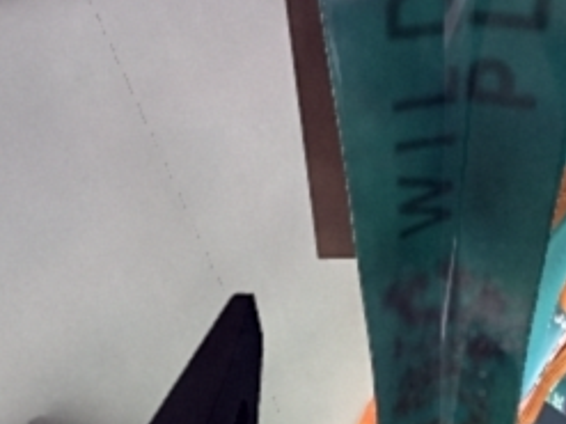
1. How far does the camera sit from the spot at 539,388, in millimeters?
548 mm
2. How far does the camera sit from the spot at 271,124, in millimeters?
396 mm
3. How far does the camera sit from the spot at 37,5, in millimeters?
288 mm
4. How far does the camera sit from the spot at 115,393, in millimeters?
421 mm
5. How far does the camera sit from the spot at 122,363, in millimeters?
413 mm
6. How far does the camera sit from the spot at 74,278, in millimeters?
364 mm
